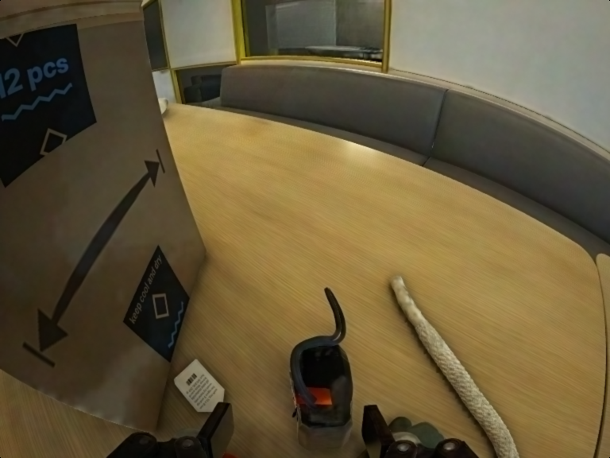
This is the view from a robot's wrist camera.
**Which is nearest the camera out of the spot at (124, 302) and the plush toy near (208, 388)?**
The spot at (124, 302).

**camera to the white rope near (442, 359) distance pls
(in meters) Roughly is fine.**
0.18 meters or so.

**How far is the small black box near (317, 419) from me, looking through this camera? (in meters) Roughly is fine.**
0.11 meters, roughly.

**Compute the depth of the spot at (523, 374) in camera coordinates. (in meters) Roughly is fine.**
I'd estimate 0.16 meters.

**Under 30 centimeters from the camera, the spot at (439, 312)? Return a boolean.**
True

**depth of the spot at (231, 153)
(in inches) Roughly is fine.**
The spot at (231, 153) sits about 19 inches away.

